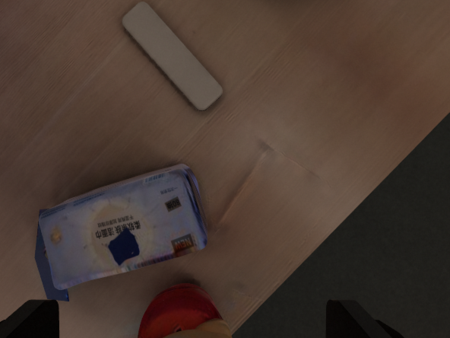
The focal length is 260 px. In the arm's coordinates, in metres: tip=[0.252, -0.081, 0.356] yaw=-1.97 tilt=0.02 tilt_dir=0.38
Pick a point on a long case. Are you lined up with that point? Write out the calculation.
Long case: pixel (199, 80)
Going straight down, the gripper lands at: (206, 186)
Error right in the image ≈ -0.009 m
Error up in the image ≈ 0.149 m
Image right, in the arm's axes = (cos(yaw), sin(yaw)) = (cos(-1.97), sin(-1.97)) = (-0.389, -0.921)
Image up, in the arm's axes = (-sin(yaw), cos(yaw)) = (0.921, -0.389)
Move = error right × image right + error up × image up = -0.009 × (-0.389, -0.921) + 0.149 × (0.921, -0.389) = (0.141, -0.050) m
Goal = tip + move = (0.252, -0.081) + (0.141, -0.050) = (0.393, -0.131) m
Length of the move = √(0.141² + (-0.050)²) = 0.150 m
Lined up (within 0.02 m)? 0.150 ≥ 0.02, so no
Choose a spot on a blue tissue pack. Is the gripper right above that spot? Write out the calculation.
Blue tissue pack: pixel (134, 205)
Going straight down, the gripper lands at: (206, 186)
Error right in the image ≈ -0.081 m
Error up in the image ≈ -0.010 m
Image right, in the arm's axes = (cos(yaw), sin(yaw)) = (cos(-1.97), sin(-1.97)) = (-0.389, -0.921)
Image up, in the arm's axes = (-sin(yaw), cos(yaw)) = (0.921, -0.389)
Move = error right × image right + error up × image up = -0.081 × (-0.389, -0.921) + (-0.010) × (0.921, -0.389) = (0.022, 0.078) m
Goal = tip + move = (0.252, -0.081) + (0.022, 0.078) = (0.274, -0.003) m
Length of the move = √(0.022² + 0.078²) = 0.081 m
Lined up (within 0.02 m)? 0.081 ≥ 0.02, so no
